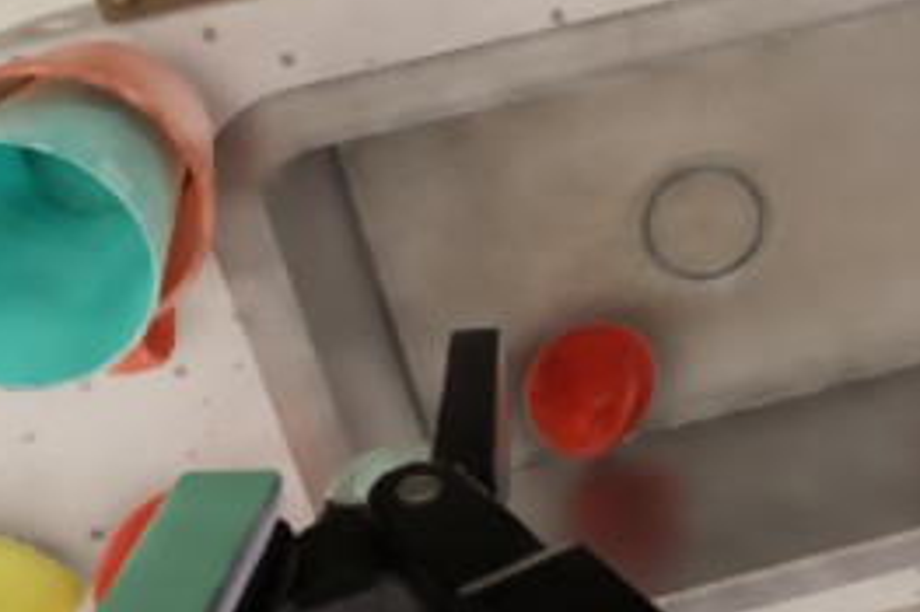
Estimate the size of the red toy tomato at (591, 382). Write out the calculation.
Real size: about 4.5 cm
Edge pixels: (556, 454), (620, 325)
Size in pixels = sqrt((620 - 556)^2 + (454 - 325)^2) = 144 px
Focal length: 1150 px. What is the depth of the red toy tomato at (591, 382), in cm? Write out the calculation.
Depth = focal length * real size / size in pixels = 1150 * 4.5 / 144 = 35.9 cm
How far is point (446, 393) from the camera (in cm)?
14.1
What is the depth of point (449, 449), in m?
0.129
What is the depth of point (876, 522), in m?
0.343
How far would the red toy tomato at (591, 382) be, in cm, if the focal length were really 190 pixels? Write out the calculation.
Depth = focal length * real size / size in pixels = 190 * 4.5 / 144 = 5.9 cm
